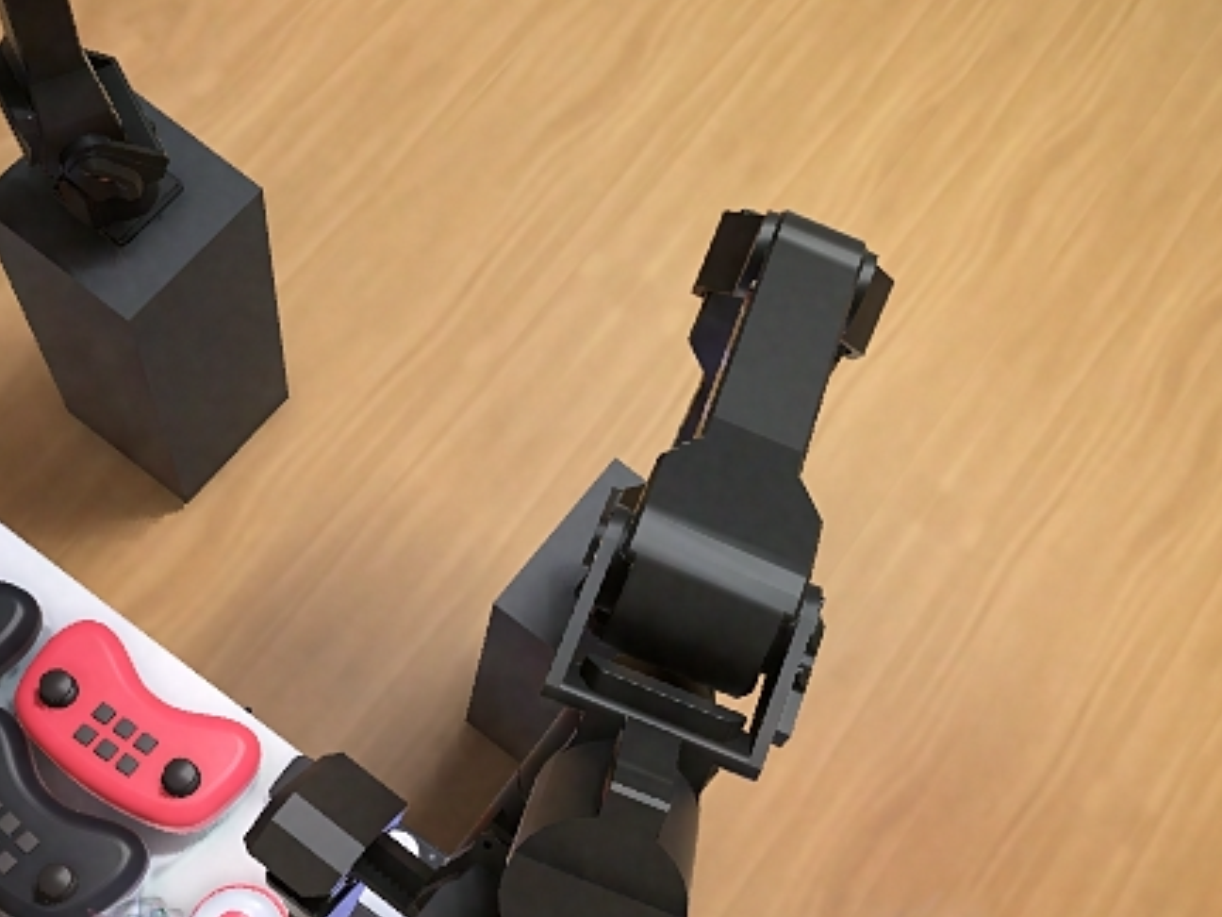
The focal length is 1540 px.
- In the real world, how long is the red game controller at (x=142, y=745)?
- 15.3 cm
- Distance of the red game controller at (x=142, y=745) from the lens?
- 94.5 cm
- Does the red game controller at (x=142, y=745) fit in 3 cm of space side to side? Write 1 for yes and 0 for no.
- 0
